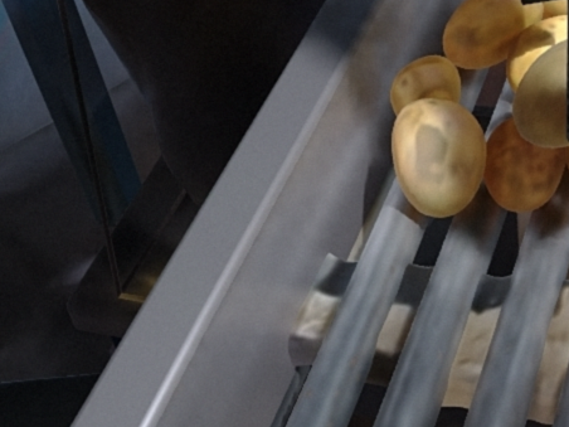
For the potato located at <421, 151> and the surface at <57, 421>, whose distance to the camera is larger?
surface at <57, 421>

Range to the surface at <214, 5>? Give it in m. Round it. Digits only.
0.88

Where along the depth axis is the surface at <364, 116>, counting from the camera? Give it in m. Round it. Digits only.
0.52

What is the distance between the camera and the surface at <228, 402>? Give it in m. Round it. Digits only.
0.42

Is the surface at <32, 6> at a shallower depth than the surface at <458, 212>?
No.

What's the 3D distance the surface at <32, 6> to the potato located at <421, 151>? Give it in m. Round it. Digits only.
0.69

